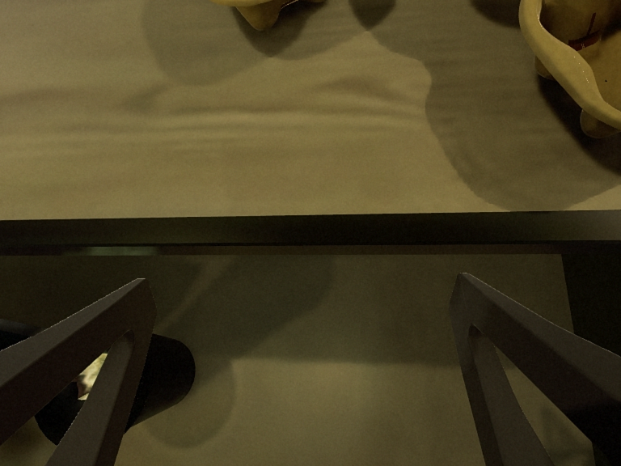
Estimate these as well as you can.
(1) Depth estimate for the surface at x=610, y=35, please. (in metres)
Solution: 0.225 m
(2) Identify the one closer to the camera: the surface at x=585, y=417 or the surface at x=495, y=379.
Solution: The surface at x=585, y=417
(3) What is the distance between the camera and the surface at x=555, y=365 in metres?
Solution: 0.068 m
